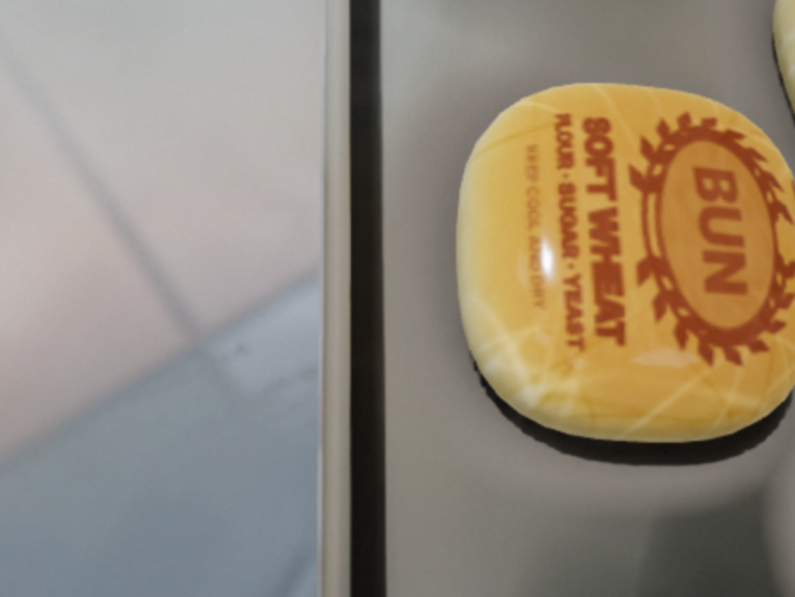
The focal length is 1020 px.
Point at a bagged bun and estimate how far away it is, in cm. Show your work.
Pixel: (607, 231)
Edge pixels: (635, 84), (635, 440)
Span in the image = 440 − 84 = 356 px
Real span ≈ 9.2 cm
Distance = focal length × real span ÷ span in the image = 1020 × 9.2 ÷ 356 = 26.4 cm
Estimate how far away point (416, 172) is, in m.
0.28
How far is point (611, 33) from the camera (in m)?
0.30
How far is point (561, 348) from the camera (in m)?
0.24
